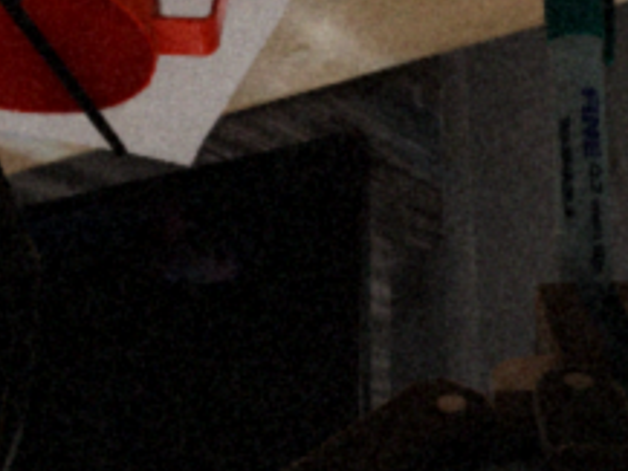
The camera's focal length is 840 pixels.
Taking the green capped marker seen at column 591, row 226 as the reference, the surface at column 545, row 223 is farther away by 1.21 metres.
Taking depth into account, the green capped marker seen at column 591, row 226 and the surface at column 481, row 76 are 1.36 metres apart.
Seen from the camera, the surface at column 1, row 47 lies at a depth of 0.45 metres.
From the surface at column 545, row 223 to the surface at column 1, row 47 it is 1.06 metres.
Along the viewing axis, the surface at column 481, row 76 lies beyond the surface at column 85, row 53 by 1.01 metres.
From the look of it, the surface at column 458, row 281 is 1.32 metres from the camera.
